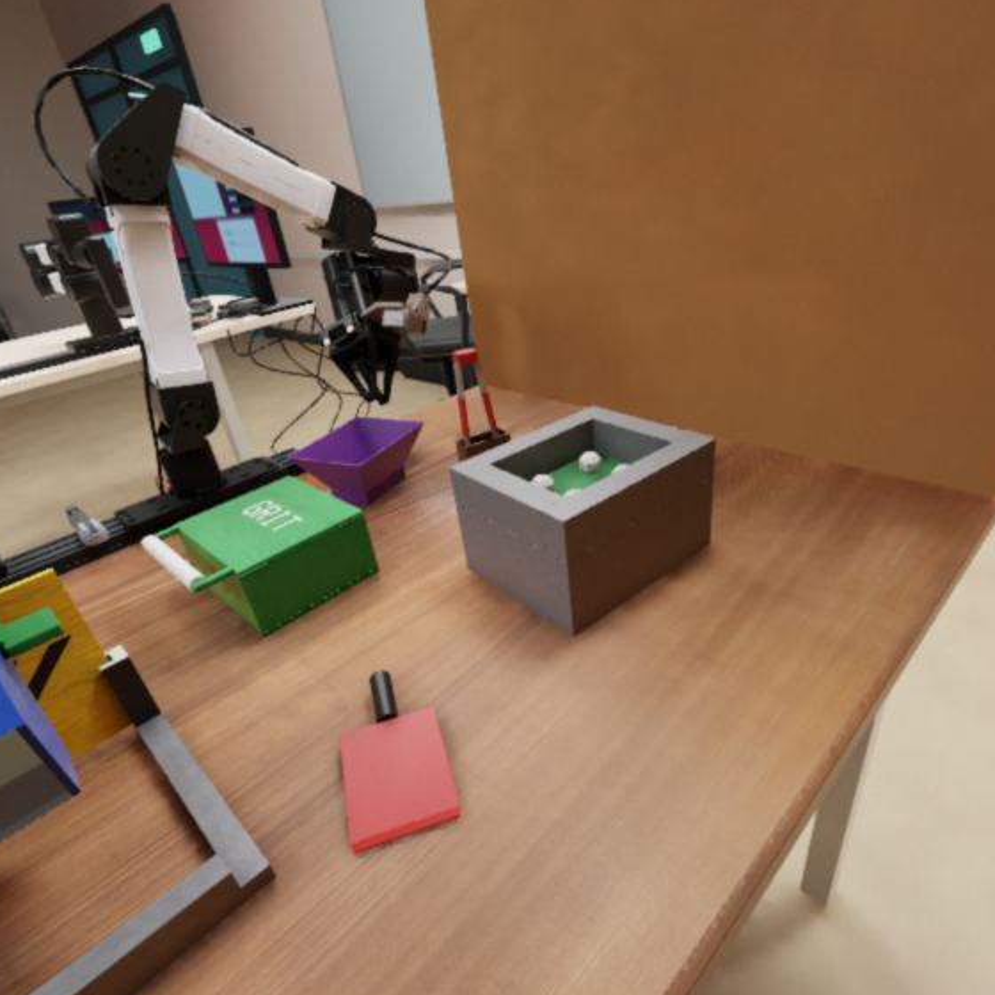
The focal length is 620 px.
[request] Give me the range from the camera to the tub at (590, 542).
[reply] 497 millimeters
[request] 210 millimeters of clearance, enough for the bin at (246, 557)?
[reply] yes
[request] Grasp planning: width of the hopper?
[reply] 141 millimeters
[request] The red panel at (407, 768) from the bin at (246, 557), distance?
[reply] 258 millimeters
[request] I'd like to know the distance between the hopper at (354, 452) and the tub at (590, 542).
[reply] 459 millimeters
